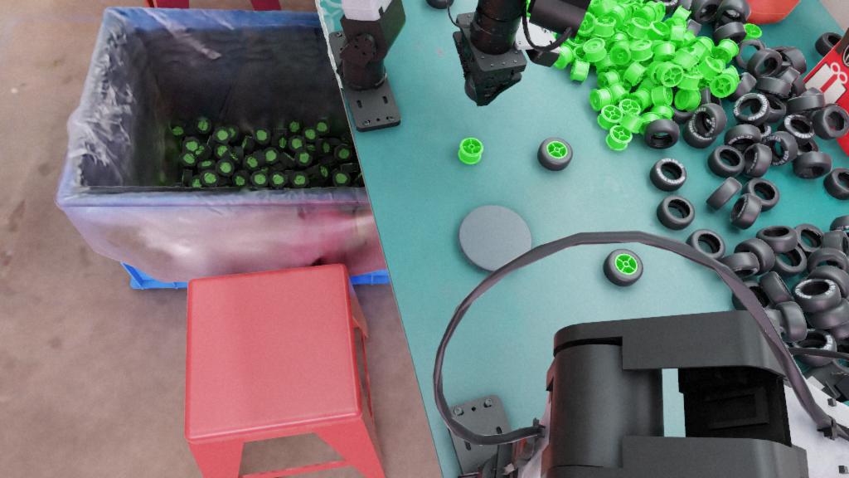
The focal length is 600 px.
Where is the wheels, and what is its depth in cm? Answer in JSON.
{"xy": [222, 168], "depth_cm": 156.9}
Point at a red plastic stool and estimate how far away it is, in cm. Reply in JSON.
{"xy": [287, 375], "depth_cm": 95.8}
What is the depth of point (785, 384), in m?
0.298
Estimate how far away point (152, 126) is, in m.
1.458
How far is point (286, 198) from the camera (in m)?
1.155
